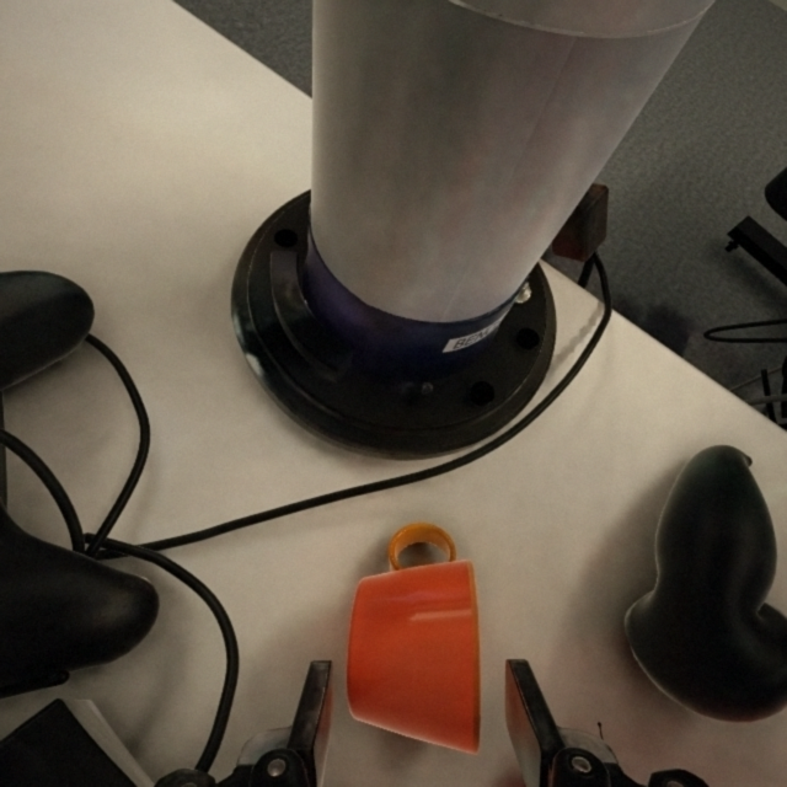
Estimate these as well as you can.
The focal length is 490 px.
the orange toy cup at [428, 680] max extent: 7.3 cm.
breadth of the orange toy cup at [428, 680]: 4.1 cm.
